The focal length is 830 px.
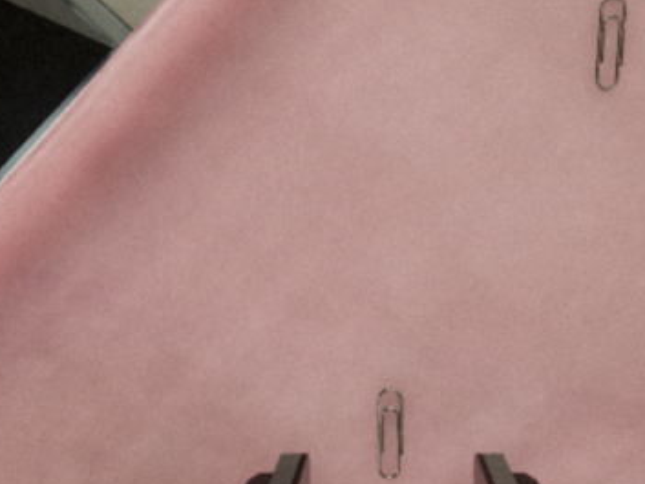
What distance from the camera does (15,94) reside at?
0.518 metres

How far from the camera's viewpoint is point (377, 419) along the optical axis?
0.253m

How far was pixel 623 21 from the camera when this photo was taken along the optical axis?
9.32 inches

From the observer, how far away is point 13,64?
48.4cm

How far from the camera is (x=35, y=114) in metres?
0.568

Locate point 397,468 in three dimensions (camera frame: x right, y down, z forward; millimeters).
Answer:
(23, 69, 254)

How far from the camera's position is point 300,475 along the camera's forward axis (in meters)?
0.191

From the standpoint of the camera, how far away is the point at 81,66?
0.565 metres

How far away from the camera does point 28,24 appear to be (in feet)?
1.506

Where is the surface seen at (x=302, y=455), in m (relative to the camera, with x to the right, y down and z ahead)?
(-0.005, 0.052, 0.204)

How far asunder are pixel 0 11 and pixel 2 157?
178mm

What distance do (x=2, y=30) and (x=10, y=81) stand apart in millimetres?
60

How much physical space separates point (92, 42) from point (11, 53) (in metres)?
0.083

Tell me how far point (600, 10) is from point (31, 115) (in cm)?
42.9

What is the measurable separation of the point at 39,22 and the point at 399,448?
0.336 m

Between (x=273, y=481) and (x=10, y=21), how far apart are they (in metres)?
0.339

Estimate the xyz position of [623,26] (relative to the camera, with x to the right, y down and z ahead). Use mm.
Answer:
(89, -64, 237)

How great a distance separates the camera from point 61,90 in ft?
1.871
